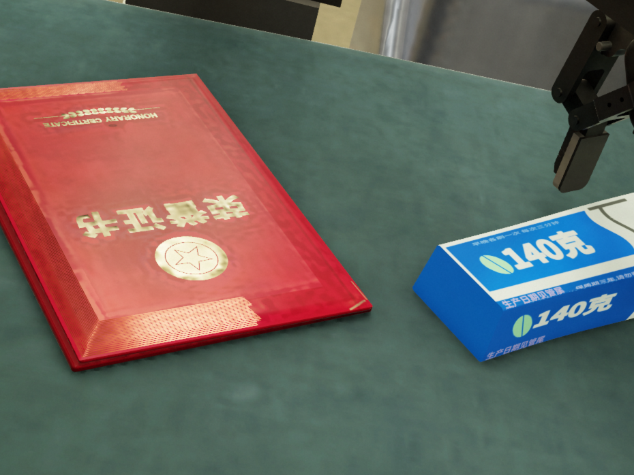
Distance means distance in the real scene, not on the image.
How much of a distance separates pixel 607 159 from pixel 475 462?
0.309 meters

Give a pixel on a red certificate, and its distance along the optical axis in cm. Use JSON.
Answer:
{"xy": [71, 186], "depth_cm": 58.9}

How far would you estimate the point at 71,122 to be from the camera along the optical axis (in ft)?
2.080

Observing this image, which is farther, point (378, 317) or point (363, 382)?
point (378, 317)

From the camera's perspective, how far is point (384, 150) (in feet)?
2.297

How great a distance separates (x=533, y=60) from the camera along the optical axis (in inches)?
37.80

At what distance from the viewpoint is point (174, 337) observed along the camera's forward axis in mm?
519

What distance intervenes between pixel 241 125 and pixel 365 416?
23.4 centimetres

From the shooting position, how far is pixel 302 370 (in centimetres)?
53.2

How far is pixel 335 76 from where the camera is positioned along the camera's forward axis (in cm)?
75.9

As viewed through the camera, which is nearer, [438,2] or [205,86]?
[205,86]

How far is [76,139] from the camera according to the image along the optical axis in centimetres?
62.3

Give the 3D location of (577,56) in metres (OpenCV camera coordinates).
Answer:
(0.139, -0.097, 0.612)

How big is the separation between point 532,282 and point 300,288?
0.374ft

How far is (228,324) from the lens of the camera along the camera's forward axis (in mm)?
533

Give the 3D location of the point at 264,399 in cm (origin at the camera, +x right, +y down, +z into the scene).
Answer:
(-2.4, 7.2, 51.3)

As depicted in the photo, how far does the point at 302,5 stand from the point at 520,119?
0.186 meters

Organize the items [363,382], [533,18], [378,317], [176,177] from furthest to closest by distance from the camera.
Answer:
[533,18], [176,177], [378,317], [363,382]
